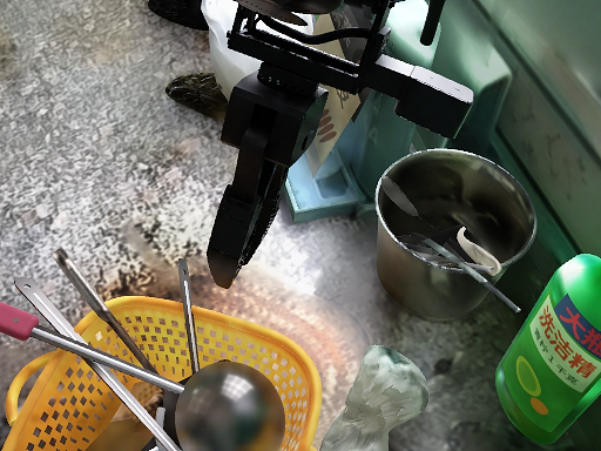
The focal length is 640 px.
What distance is the spot at pixel <210, 425> from the camera at (cm)?
=> 49.1
I want to know how far the yellow basket seen at <21, 441> is from the camera. In cm, please.
=> 49.6
I'd like the distance from the camera to the long grey metal utensil seen at <183, 267>. In cm, please.
=> 57.7
So which is further, the spot at pixel <380, 115> or the crumpled pale wad seen at <373, 402>?
=> spot at pixel <380, 115>
i need the depth for the pink handled steel ladle seen at <206, 418>
In cm, please.
=> 49.3
